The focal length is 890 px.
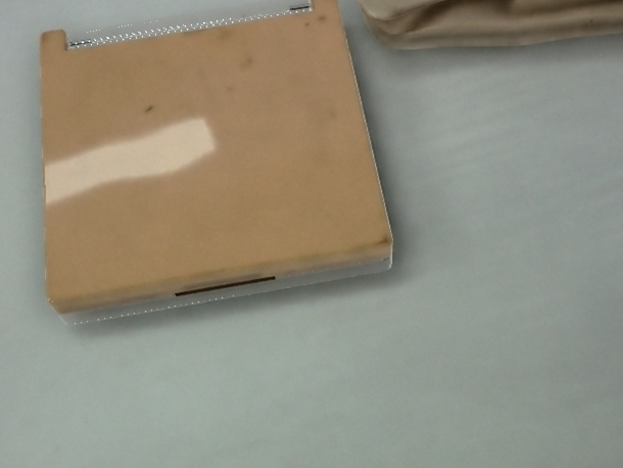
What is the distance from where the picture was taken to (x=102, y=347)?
18.0 cm

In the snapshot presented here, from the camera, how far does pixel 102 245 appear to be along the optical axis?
6.93 inches

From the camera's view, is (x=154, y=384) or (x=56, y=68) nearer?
(x=154, y=384)

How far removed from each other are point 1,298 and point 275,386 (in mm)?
61

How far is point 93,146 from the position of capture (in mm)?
187

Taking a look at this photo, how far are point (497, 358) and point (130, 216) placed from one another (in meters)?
0.078

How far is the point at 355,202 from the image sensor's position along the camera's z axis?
17.7 centimetres

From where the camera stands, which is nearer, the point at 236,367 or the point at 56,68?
the point at 236,367

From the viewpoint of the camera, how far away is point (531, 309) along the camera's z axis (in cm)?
17.8

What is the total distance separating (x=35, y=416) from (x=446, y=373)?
8.0 centimetres

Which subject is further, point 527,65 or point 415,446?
point 527,65

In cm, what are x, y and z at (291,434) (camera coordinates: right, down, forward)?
(-0.4, 3.8, 16.9)

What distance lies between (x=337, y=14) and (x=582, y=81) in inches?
2.28

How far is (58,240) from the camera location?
17.7 cm

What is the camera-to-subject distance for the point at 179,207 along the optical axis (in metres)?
0.179

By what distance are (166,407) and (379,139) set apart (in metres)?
0.074

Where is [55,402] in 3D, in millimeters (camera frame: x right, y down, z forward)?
(-50, 33, 175)

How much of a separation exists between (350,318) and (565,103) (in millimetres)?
71

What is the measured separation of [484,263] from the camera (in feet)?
0.601

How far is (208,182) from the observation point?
0.181 metres

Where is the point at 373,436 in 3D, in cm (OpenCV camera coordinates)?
(1.2, 3.8, 16.8)
